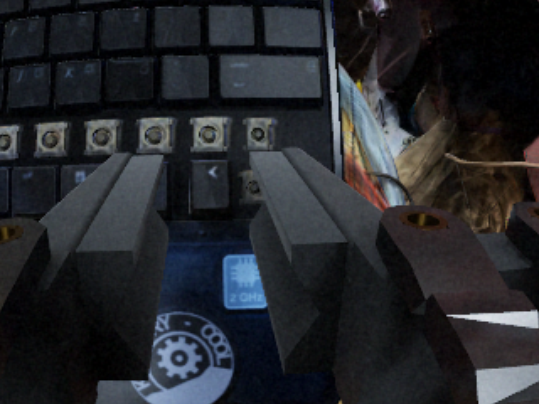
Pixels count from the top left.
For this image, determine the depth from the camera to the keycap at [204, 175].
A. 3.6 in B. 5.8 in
B
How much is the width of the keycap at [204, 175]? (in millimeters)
14 mm
